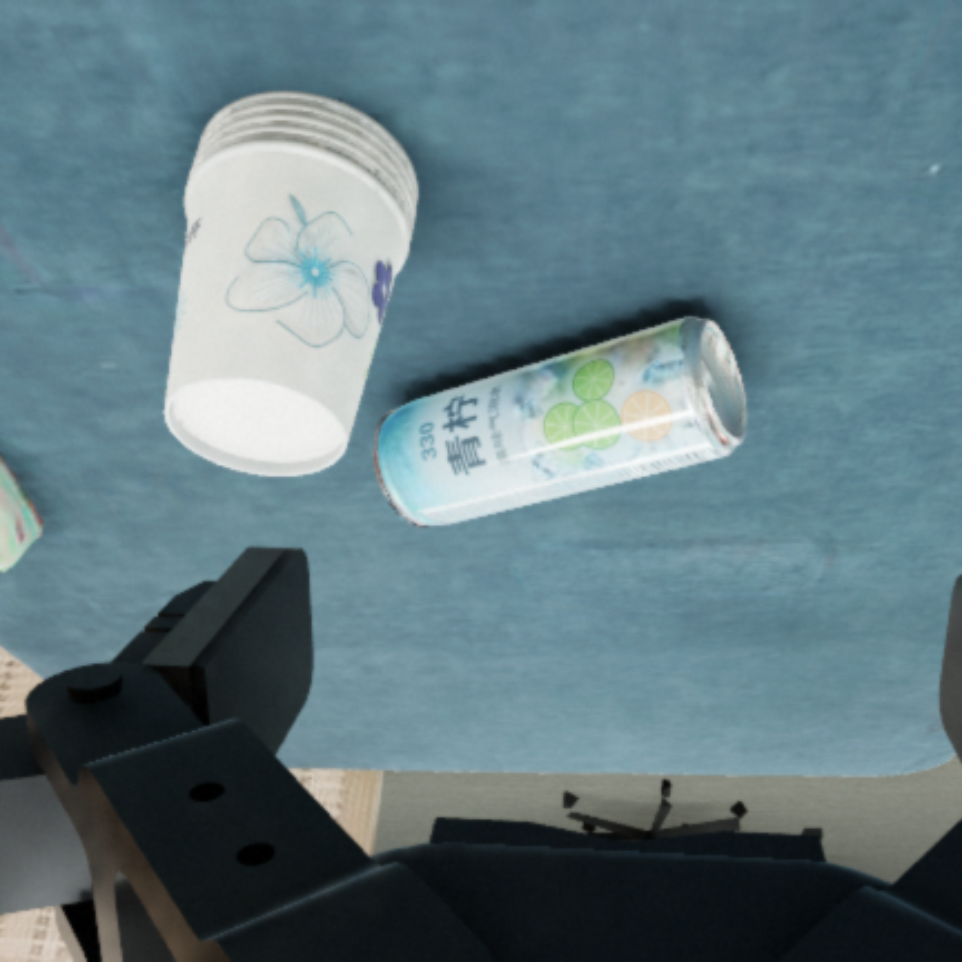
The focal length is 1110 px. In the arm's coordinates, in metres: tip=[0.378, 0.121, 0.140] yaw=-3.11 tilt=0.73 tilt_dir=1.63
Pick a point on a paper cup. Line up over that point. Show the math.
Paper cup: at (239, 125)
Going straight down, the gripper lands: above the picture
Gap right in the picture: about -0.117 m
Gap up in the picture: about -0.095 m
Picture right, in the arm's axes = (cos(yaw), sin(yaw)) = (cos(-3.11), sin(-3.11)) = (-1.000, -0.032)
Picture up, in the arm's axes = (-sin(yaw), cos(yaw)) = (0.032, -1.000)
Move = gap right * picture right + gap up * picture up = -0.117 * (-1.000, -0.032) + (-0.095) * (0.032, -1.000) = (0.114, 0.099) m
Target = tip + move = (0.378, 0.121) + (0.114, 0.099) = (0.492, 0.220) m
Distance to move = sqrt(0.114^2 + 0.099^2) = 0.151 m
Already lined up (within 0.02 m)? 0.151 >= 0.02, so no
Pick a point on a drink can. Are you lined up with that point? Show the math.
Drink can: at (613, 410)
Going straight down, the gripper lands: above the picture
Gap right in the picture: about 0.000 m
Gap up in the picture: about -0.202 m
Picture right, in the arm's axes = (cos(yaw), sin(yaw)) = (cos(-3.11), sin(-3.11)) = (-1.000, -0.032)
Picture up, in the arm's axes = (-sin(yaw), cos(yaw)) = (0.032, -1.000)
Move = gap right * picture right + gap up * picture up = 0.000 * (-1.000, -0.032) + (-0.202) * (0.032, -1.000) = (-0.006, 0.202) m
Target = tip + move = (0.378, 0.121) + (-0.006, 0.202) = (0.372, 0.323) m
Distance to move = sqrt((-0.006)^2 + 0.202^2) = 0.202 m
Lined up (within 0.02 m)? 0.202 >= 0.02, so no
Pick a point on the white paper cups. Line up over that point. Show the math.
White paper cups: at (350, 154)
Going straight down, the gripper lands: above the picture
Gap right in the picture: about -0.083 m
Gap up in the picture: about -0.101 m
Picture right, in the arm's axes = (cos(yaw), sin(yaw)) = (cos(-3.11), sin(-3.11)) = (-1.000, -0.032)
Picture up, in the arm's axes = (-sin(yaw), cos(yaw)) = (0.032, -1.000)
Move = gap right * picture right + gap up * picture up = -0.083 * (-1.000, -0.032) + (-0.101) * (0.032, -1.000) = (0.080, 0.104) m
Target = tip + move = (0.378, 0.121) + (0.080, 0.104) = (0.458, 0.225) m
Distance to move = sqrt(0.080^2 + 0.104^2) = 0.131 m
Already lined up (within 0.02 m)? 0.131 >= 0.02, so no
